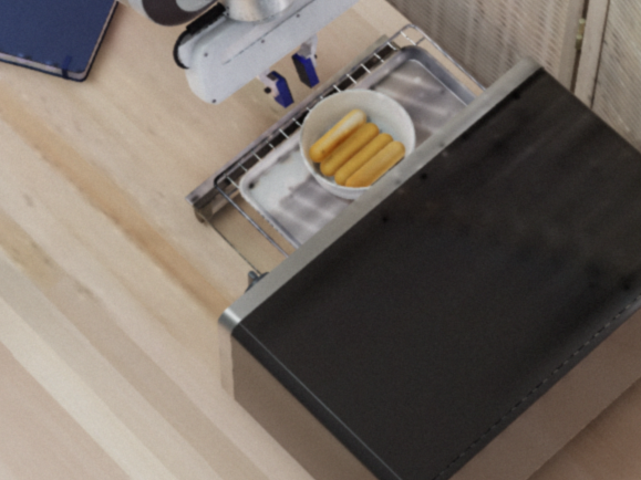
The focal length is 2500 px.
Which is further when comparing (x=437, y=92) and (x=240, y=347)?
(x=437, y=92)

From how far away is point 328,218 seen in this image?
245.9 centimetres

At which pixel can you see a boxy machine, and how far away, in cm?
(469,379), 226.6 cm

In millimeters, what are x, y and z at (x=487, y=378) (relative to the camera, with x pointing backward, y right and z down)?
(-2266, 151, 125)

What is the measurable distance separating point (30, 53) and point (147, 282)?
297mm

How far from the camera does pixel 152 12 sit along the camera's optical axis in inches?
91.46

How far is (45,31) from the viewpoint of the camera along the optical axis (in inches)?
105.72

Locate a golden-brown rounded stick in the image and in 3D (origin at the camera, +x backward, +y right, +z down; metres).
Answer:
(333, 165), at (-2.458, 0.013, -0.073)

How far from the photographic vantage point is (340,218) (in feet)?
7.691

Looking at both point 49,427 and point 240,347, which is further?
point 49,427

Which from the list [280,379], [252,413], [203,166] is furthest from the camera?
[203,166]

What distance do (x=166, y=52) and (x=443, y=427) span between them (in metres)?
0.641

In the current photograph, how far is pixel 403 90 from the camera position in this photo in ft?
8.273

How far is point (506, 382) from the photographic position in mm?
2264

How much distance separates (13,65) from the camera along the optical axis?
8.831 ft

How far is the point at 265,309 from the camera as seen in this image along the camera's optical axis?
230.6 centimetres

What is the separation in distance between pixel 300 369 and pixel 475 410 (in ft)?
0.534

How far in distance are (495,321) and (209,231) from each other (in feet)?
1.362

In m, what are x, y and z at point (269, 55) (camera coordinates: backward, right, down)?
(-2.474, -0.050, -0.182)
